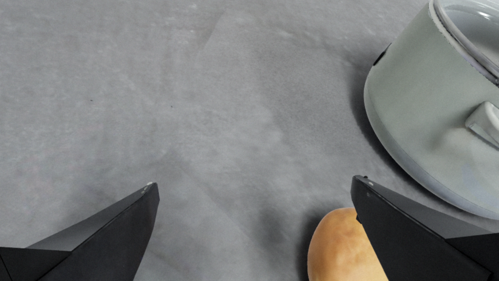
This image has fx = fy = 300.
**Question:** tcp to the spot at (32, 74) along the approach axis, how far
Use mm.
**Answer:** 162 millimetres

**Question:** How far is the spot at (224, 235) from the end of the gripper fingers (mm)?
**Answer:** 115 millimetres

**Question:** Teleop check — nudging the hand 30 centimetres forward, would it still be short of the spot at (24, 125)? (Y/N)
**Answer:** N

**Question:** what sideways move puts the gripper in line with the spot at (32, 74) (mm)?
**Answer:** 202 millimetres left

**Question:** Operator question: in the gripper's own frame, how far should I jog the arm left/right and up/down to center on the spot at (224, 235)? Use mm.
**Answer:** 22 millimetres left / 86 millimetres down

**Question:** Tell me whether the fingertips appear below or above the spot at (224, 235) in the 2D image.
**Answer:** above

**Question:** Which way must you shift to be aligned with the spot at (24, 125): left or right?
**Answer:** left

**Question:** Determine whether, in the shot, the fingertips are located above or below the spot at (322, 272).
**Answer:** above

